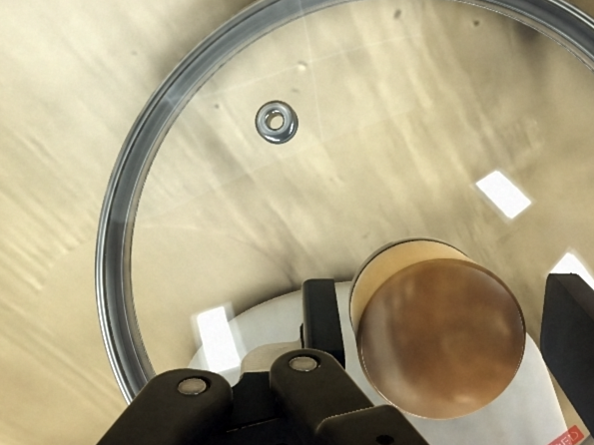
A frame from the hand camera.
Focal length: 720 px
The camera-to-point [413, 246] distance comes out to 16.7 centimetres.
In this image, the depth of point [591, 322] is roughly 13.8 centimetres.
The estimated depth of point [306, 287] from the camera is 15.6 centimetres.
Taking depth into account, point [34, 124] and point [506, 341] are 15.3 centimetres apart.
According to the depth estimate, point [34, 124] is 22.1 centimetres from the camera.
